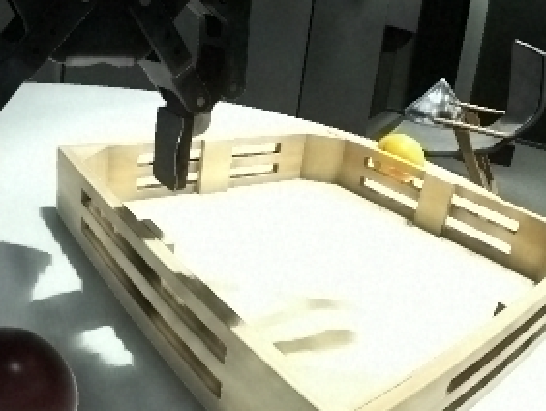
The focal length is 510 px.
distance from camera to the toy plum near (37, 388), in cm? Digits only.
15.9
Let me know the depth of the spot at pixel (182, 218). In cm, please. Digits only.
38.9
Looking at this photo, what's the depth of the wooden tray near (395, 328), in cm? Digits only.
28.8
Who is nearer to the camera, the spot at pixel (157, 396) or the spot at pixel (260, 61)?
spot at pixel (157, 396)
